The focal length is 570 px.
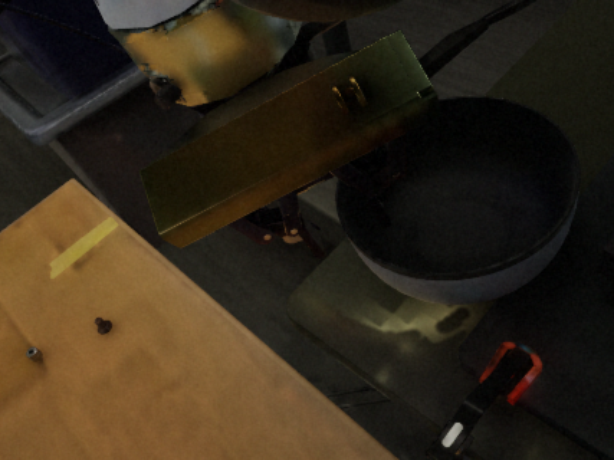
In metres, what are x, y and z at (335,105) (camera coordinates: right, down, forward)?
(0.012, -0.052, 0.241)

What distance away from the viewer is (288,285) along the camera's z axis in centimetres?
145.9

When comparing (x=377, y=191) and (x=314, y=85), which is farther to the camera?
(x=377, y=191)

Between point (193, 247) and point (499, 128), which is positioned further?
point (193, 247)

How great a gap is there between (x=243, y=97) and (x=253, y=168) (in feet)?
0.15

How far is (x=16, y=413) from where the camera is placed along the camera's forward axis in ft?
1.68

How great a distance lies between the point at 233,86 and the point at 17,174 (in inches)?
80.91

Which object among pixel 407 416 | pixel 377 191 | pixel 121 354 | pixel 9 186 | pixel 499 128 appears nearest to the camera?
pixel 377 191

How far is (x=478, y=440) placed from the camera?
1.250ft

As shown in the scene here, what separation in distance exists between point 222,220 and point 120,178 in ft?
4.15

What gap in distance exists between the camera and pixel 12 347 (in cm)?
56.2

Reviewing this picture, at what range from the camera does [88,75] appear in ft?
4.16

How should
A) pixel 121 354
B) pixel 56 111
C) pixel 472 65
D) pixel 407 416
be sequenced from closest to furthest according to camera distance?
pixel 121 354 → pixel 407 416 → pixel 56 111 → pixel 472 65

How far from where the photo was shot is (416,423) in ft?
3.81

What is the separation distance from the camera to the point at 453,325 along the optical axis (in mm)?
439

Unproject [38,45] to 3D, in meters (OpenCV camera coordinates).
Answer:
(-0.546, -0.375, 1.168)

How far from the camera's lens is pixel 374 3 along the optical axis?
163mm

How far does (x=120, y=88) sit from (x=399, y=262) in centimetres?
100.0

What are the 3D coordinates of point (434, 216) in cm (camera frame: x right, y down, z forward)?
(11.3, -1.2, 50.6)

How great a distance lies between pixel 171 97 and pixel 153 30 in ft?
0.11

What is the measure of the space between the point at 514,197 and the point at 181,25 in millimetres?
333

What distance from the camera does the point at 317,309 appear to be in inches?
18.84

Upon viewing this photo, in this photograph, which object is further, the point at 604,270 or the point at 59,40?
the point at 59,40
